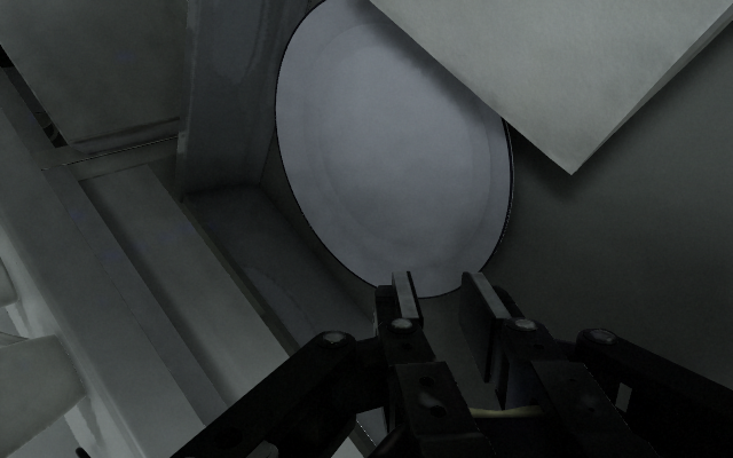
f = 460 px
[request] Q: lateral offset of the surface at [25, 176] from the end effector's fingertips.
[reply] left 24.9 centimeters
[request] Is the surface at [728, 279] to the gripper's left or to its right?
[reply] right
[request] The surface at [206, 227], relative to the gripper: left side or right side?
[reply] left
